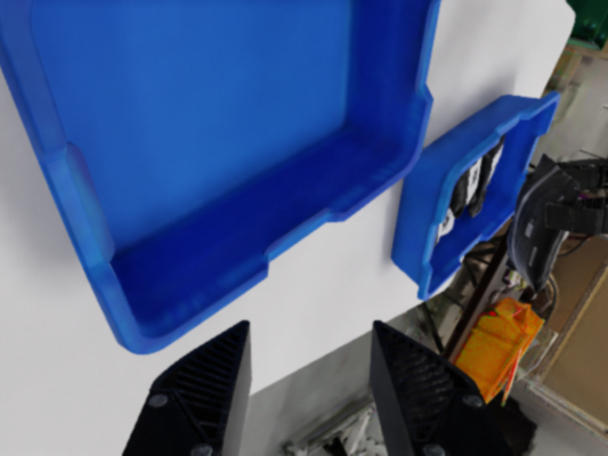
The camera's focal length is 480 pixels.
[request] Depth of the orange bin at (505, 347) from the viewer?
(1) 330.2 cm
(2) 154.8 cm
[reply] (2)
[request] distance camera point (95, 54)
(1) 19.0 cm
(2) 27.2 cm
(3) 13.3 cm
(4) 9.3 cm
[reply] (2)
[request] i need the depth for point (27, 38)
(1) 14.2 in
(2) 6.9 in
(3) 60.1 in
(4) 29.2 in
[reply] (2)
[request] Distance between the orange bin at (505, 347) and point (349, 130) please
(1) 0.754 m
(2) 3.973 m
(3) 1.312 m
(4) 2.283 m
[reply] (3)
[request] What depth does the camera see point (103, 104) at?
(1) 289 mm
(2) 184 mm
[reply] (1)
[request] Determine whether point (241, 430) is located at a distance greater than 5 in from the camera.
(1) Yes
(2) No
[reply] (1)
